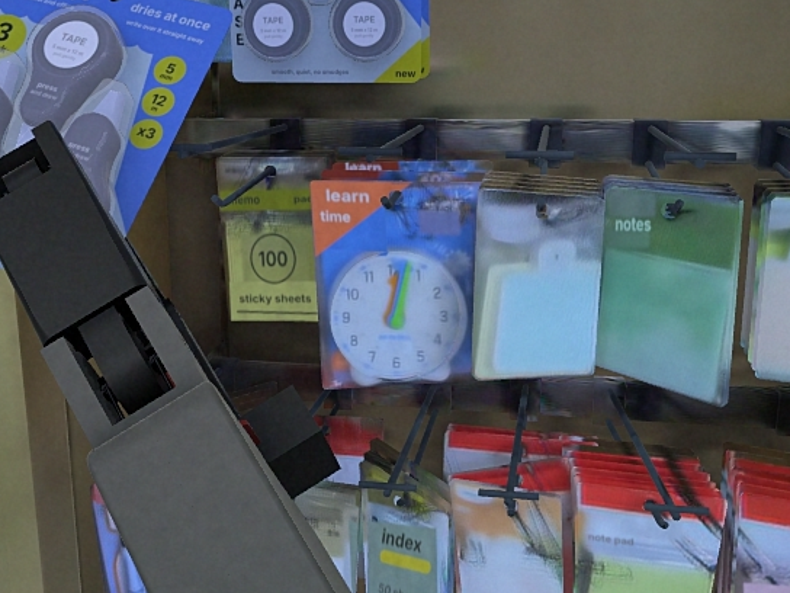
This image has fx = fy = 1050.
What width must the gripper clear to close on the pale blue notepad at pixel <540, 320>?

81 mm

Depth reading at the black hook rack at pixel <763, 146>?

740 mm

What would the pale blue notepad at pixel <540, 320> measure tip to tip?

117 mm

Say the depth of the pale blue notepad at pixel <540, 320>.

643 mm

